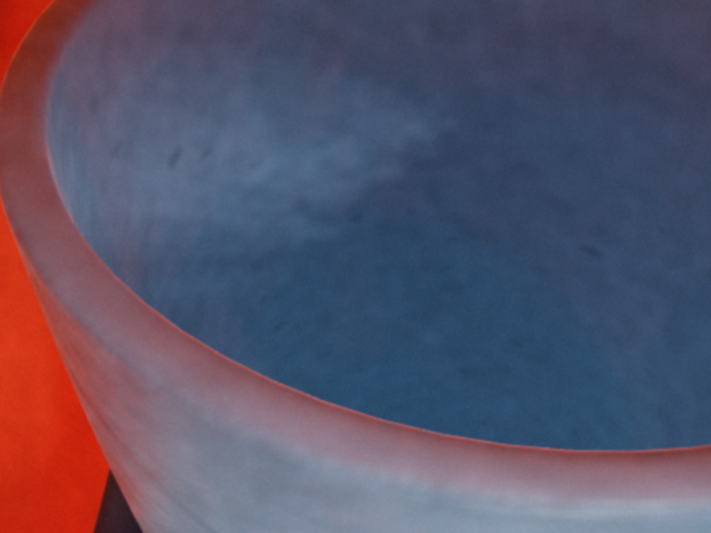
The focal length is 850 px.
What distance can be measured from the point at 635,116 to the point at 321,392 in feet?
0.214

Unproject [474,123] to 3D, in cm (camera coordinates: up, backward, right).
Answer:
(1.9, -11.4, 1.6)

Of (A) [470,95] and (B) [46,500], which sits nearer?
(A) [470,95]

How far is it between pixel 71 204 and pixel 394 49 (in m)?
0.052

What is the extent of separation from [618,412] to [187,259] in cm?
6.6

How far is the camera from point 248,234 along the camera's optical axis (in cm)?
11.2

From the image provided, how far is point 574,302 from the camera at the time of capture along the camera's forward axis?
0.406 feet

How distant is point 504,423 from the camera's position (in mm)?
143

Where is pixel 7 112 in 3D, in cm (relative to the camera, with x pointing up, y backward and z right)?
(1.1, -6.1, -2.5)

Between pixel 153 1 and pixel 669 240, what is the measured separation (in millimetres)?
68

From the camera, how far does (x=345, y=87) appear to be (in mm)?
108

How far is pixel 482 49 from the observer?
0.106 metres

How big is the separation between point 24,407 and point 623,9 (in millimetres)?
131

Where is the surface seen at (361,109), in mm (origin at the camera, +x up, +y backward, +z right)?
(20, -111, 1)

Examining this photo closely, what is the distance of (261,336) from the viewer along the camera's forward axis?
12.3 cm

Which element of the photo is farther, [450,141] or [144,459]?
[450,141]

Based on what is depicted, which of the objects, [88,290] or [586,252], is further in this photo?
[586,252]

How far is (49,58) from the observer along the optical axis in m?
0.066

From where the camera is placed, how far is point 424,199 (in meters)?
0.122

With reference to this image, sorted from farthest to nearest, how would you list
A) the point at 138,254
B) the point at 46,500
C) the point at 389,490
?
1. the point at 46,500
2. the point at 138,254
3. the point at 389,490

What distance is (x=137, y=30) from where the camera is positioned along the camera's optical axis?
0.081m

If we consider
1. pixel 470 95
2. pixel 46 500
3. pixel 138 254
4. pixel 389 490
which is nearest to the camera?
pixel 389 490

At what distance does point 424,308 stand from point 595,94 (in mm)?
44
